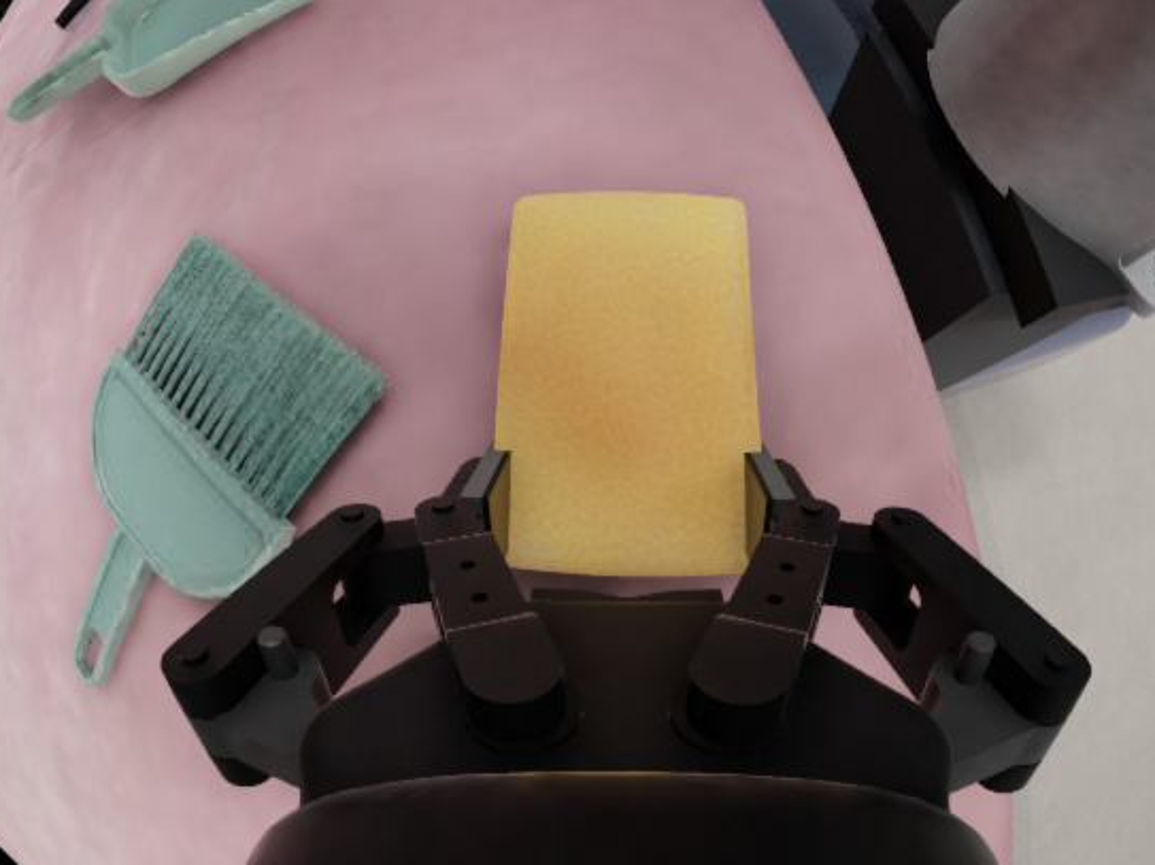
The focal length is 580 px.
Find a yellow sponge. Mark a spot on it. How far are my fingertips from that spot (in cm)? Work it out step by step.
Where the fingertips would meet: pixel (627, 478), depth ≈ 15.6 cm
Yellow sponge: pixel (605, 311), depth ≈ 15.5 cm
Ahead = object depth - fingertip depth = 15.5 - 15.6 = -0.1 cm
Right of the fingertips ≈ -0.6 cm
Down from the fingertips ≈ -4.5 cm
Straight-line distance = √(ahead² + right² + down²) = √((-0.1)² + (-0.6)² + (-4.5)²) = 4.5 cm
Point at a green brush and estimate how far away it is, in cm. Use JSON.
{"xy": [281, 396], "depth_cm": 17.3}
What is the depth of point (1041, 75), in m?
0.141
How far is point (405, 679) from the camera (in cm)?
6.7
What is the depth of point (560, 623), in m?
0.080
